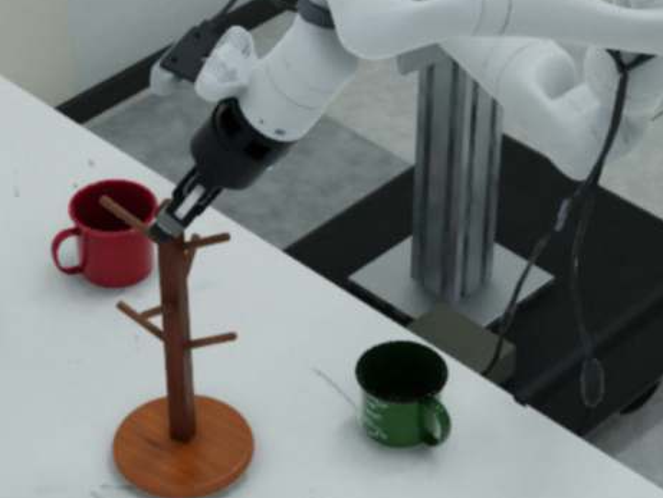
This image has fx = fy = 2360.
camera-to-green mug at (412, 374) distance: 2.53 metres
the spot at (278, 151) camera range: 2.14 metres
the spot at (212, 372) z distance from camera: 2.57 metres
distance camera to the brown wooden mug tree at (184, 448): 2.45 metres
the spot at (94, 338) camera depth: 2.61 metres
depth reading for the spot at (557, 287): 3.21 metres
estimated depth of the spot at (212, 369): 2.58 metres
